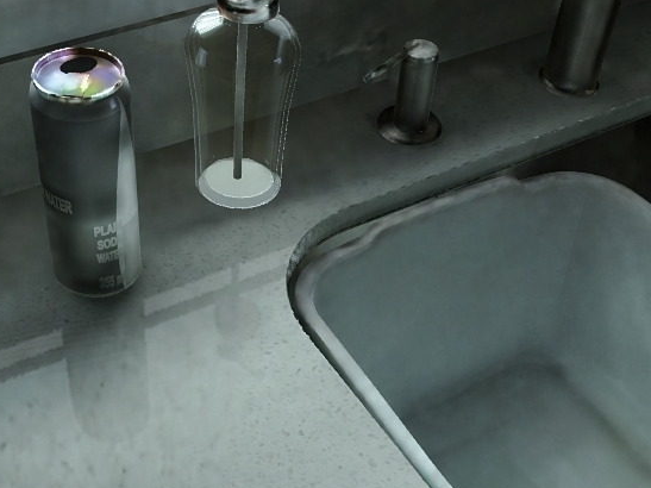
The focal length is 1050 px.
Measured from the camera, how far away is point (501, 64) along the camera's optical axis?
0.923 meters

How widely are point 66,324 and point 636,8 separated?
632 mm

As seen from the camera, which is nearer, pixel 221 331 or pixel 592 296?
pixel 221 331

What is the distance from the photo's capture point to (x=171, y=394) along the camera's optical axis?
24.42 inches

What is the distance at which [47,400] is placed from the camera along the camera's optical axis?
1.996 feet

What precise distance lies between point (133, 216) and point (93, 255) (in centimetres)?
3.5

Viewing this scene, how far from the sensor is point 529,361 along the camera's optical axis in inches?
37.43

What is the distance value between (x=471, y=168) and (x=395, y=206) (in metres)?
0.071

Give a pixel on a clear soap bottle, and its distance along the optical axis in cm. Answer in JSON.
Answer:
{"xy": [231, 106], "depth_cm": 69.0}

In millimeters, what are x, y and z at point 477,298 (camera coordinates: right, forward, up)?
(125, 876, -45)

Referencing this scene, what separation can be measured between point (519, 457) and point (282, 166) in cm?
31.7

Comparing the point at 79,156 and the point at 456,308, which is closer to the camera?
the point at 79,156

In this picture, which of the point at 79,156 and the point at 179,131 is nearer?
the point at 79,156

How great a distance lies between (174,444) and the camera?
1.944 ft

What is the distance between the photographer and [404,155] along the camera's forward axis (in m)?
0.817

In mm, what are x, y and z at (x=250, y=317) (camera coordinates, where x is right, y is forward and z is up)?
(-48, 674, -47)

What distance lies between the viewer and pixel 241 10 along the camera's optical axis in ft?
2.191

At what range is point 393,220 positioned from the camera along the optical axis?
0.777 metres

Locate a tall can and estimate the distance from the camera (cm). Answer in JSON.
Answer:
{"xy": [91, 137], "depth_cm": 58.7}
